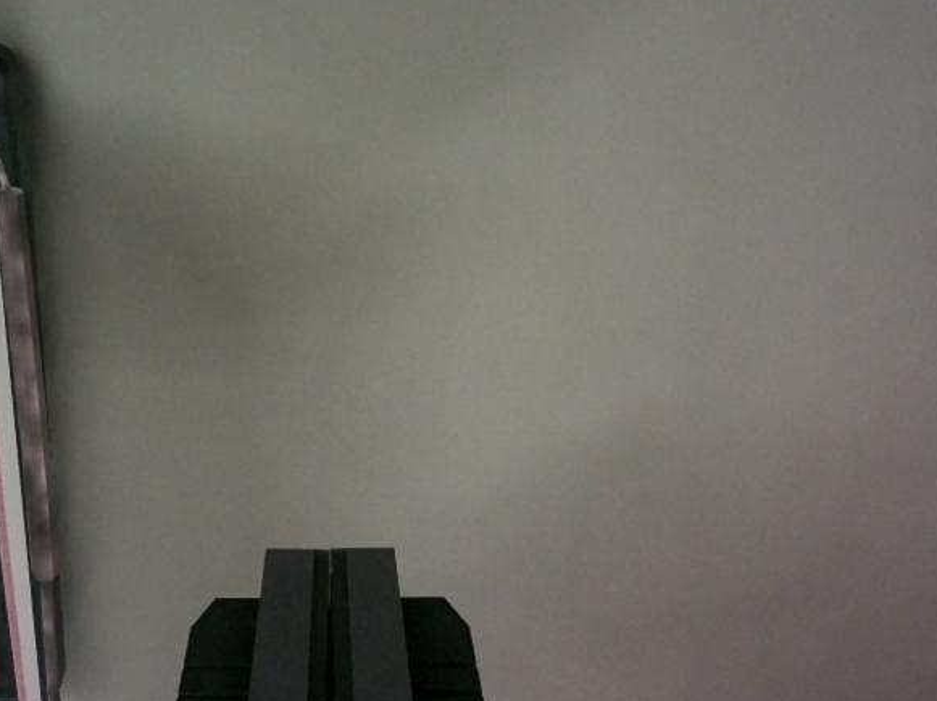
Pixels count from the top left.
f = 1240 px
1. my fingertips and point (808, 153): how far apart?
About 4.8 inches.
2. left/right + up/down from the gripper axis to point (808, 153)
Right 3.1 inches; up 1.2 inches.
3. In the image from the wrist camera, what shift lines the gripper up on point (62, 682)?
Left 2.0 inches; down 2.8 inches.
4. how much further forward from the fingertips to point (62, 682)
About 3.4 inches.
